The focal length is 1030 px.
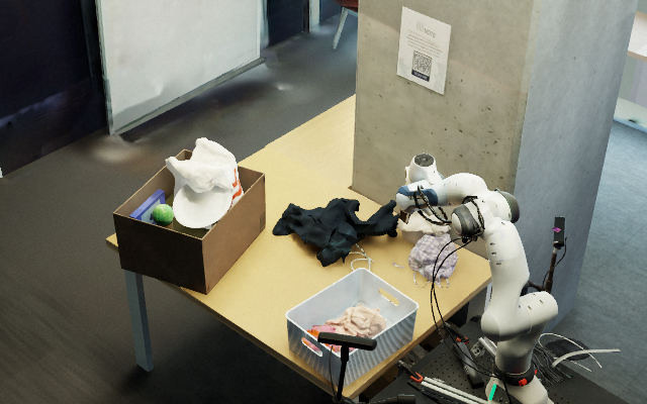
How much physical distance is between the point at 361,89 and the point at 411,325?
1.011m

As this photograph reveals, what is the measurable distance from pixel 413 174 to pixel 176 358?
160.7 cm

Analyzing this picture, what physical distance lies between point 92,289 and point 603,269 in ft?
8.199

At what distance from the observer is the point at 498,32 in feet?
11.373

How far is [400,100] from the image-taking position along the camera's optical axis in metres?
3.921

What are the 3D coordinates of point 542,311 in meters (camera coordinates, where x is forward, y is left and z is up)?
(3.108, -0.662, -0.332)

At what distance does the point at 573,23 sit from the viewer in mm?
3567

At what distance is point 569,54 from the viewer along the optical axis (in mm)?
3644

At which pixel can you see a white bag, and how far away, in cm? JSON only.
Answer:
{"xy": [194, 171], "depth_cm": 373.0}

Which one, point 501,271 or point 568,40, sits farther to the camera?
point 568,40

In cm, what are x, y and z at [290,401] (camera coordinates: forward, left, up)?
(436.0, 13.9, -84.7)

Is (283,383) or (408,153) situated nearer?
(408,153)

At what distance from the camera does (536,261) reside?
13.866 feet

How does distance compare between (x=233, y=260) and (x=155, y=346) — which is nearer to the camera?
(x=233, y=260)

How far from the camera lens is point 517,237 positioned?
3075mm

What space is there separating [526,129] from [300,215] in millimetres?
955

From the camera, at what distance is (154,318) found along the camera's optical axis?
476.5 centimetres

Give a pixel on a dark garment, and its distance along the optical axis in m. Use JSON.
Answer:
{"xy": [326, 227], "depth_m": 3.903}

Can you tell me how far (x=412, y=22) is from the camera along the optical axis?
3.699m
